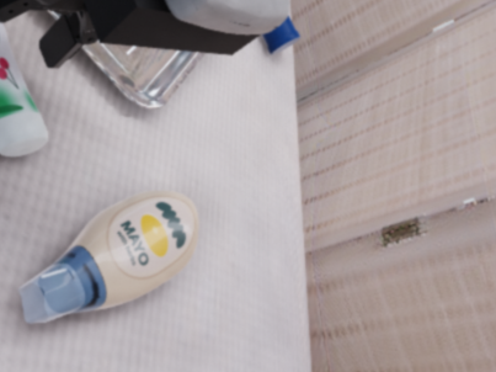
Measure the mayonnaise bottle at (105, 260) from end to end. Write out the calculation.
True span ≈ 14.2 cm
Edge pixels: (22, 302), (197, 215)
Span in the image = √((197 - 22)² + (302 - 215)²) = 195 px
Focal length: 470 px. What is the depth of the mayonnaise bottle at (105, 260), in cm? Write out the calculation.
Depth = focal length × true span / span in the image = 470 × 14.2 / 195 = 34.2 cm
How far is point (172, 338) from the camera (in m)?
0.39
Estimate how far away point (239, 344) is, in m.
0.44
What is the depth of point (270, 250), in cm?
52.5
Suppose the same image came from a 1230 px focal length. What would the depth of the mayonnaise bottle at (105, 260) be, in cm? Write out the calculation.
Depth = focal length × true span / span in the image = 1230 × 14.2 / 195 = 89.6 cm
